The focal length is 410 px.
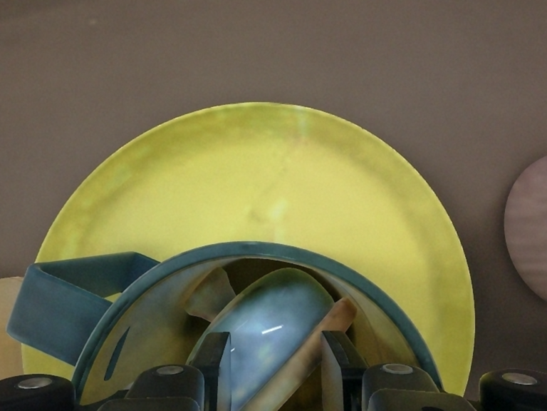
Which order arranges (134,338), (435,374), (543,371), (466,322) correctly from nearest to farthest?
(435,374) → (134,338) → (466,322) → (543,371)

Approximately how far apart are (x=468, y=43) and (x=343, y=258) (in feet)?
0.455

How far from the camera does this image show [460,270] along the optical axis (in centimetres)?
17.1

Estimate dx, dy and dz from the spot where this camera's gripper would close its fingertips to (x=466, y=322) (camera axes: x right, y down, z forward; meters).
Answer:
(0.078, 0.001, 0.052)

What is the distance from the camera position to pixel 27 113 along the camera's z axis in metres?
0.222

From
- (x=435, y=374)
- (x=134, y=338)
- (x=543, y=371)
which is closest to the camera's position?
(x=435, y=374)

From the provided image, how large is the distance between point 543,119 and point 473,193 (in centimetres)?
5.5

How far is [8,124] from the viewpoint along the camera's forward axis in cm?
22.2

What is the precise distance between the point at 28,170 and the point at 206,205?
0.107 m

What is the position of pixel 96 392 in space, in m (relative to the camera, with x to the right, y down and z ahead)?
(-0.041, 0.043, 0.095)

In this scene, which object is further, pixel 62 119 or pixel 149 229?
pixel 62 119

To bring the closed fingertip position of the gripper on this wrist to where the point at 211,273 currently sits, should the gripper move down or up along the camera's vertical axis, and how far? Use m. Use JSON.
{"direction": "up", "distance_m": 0.023}

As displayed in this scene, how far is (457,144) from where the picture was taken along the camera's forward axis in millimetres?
217

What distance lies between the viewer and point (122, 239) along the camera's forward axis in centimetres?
18.6

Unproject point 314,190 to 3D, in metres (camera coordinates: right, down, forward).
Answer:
(0.019, -0.007, 0.187)

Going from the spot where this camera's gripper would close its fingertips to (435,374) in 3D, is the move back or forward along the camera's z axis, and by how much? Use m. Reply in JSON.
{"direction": "back", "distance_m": 0.030}

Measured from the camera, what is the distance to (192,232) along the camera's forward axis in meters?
0.186

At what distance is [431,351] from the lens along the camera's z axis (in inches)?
7.07

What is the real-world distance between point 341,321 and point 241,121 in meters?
0.099

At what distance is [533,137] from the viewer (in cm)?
21.6

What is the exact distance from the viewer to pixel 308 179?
187 mm

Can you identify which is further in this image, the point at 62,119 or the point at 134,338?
the point at 62,119

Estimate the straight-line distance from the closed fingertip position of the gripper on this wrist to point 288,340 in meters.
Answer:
0.009

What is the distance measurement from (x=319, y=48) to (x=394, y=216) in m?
0.102

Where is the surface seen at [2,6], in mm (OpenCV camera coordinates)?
(-151, -111, 229)

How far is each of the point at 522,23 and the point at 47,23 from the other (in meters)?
0.260

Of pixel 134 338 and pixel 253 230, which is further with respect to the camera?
pixel 253 230
